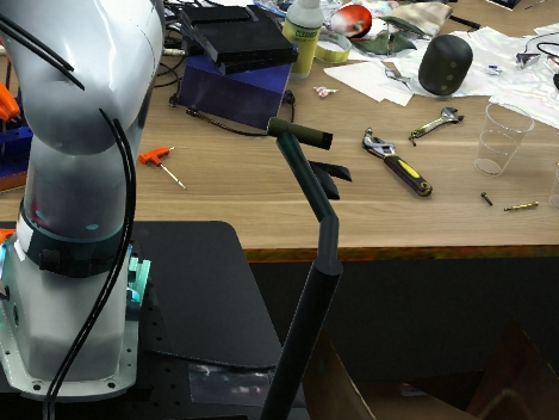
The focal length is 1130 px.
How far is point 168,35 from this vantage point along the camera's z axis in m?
2.137

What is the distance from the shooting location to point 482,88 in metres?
2.278

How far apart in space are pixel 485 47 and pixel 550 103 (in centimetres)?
21.2

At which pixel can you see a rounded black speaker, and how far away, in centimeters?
[453, 55], 215.4 centimeters

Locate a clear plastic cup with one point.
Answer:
(501,149)

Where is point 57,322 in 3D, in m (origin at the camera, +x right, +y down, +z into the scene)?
(-0.233, 0.118, 1.183)

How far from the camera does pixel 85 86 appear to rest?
100.0cm

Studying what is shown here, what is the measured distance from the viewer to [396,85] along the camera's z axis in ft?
7.230

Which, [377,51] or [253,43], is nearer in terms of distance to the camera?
[253,43]

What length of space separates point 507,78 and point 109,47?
1.458 metres

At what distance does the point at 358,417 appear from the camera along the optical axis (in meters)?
1.920

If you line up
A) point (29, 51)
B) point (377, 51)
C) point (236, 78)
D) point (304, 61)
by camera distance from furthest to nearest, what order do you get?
point (377, 51), point (304, 61), point (236, 78), point (29, 51)

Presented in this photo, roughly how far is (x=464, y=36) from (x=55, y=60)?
1574 millimetres

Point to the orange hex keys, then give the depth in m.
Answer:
(1, 93), 1.596 m

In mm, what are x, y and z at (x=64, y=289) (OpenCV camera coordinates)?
(-227, 84, 1192)

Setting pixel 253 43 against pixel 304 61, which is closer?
pixel 253 43

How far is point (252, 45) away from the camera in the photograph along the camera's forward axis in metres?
1.945

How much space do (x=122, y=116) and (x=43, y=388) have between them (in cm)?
34.0

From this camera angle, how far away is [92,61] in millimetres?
1010

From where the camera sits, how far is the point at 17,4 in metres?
1.015
